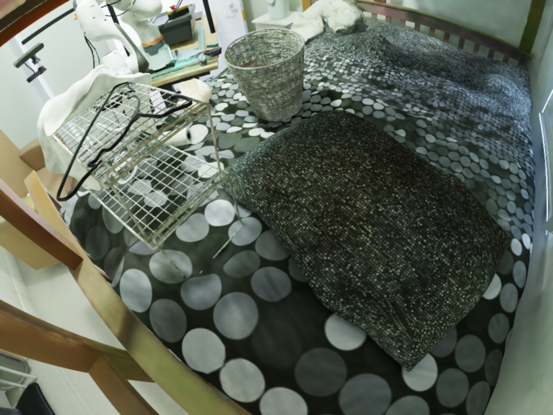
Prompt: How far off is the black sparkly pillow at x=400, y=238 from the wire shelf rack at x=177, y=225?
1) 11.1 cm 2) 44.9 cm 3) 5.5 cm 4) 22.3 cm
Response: 2

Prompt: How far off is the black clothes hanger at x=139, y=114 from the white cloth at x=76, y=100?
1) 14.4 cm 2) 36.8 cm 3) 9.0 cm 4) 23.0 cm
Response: 4

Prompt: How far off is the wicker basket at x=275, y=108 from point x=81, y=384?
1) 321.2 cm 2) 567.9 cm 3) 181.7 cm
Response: 3

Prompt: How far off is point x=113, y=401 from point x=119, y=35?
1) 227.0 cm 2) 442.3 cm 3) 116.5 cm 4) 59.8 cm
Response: 3

